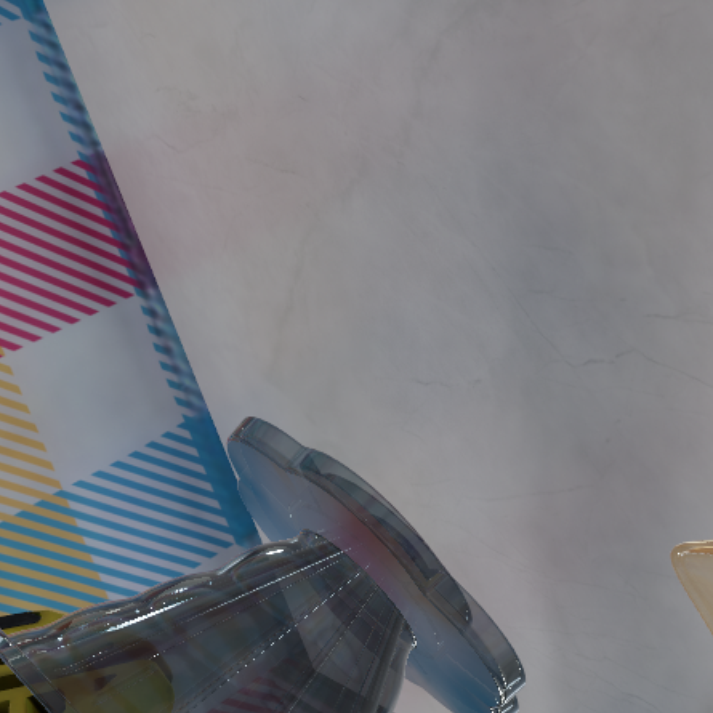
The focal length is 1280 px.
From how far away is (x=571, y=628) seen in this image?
51.3 cm

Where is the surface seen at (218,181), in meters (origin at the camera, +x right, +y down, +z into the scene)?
(-0.064, -0.081, 0.592)

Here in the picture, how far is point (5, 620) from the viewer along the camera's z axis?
1.147 ft

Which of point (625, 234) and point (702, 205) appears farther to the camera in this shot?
point (625, 234)

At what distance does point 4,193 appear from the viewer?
0.740 metres

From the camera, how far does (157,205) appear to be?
662 mm

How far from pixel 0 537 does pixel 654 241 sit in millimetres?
500

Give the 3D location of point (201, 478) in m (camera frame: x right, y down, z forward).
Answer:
(-0.098, 0.076, 0.820)

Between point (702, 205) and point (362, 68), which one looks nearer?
point (702, 205)

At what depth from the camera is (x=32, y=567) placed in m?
0.766

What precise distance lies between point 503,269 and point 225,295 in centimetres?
23.4

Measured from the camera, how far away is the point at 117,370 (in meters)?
0.785

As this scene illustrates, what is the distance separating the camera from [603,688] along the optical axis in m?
0.513

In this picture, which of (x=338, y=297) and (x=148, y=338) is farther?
(x=148, y=338)

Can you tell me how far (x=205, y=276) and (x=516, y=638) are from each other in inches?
9.36

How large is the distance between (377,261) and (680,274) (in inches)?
6.39

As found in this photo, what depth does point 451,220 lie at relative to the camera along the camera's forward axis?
0.453 meters
